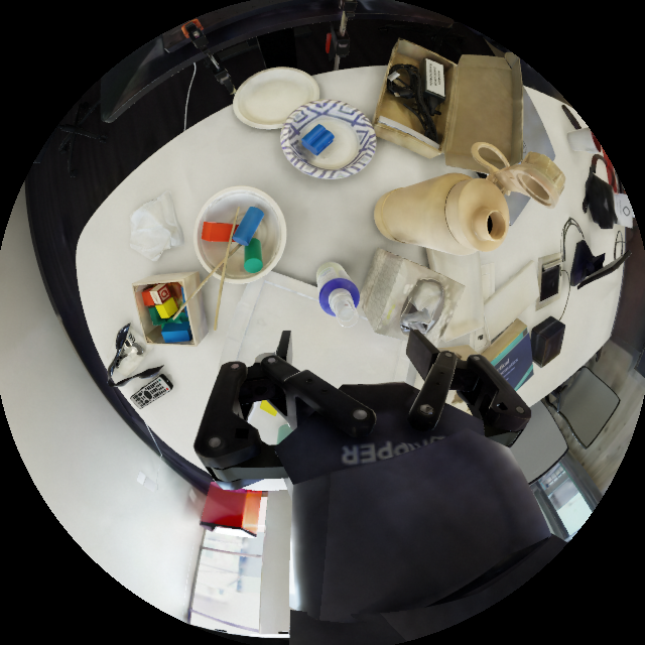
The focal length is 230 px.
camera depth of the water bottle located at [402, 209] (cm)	24
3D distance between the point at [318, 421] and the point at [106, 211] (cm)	61
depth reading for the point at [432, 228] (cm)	19
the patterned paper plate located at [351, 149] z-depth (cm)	31
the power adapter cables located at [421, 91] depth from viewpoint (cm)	23
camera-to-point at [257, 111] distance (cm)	27
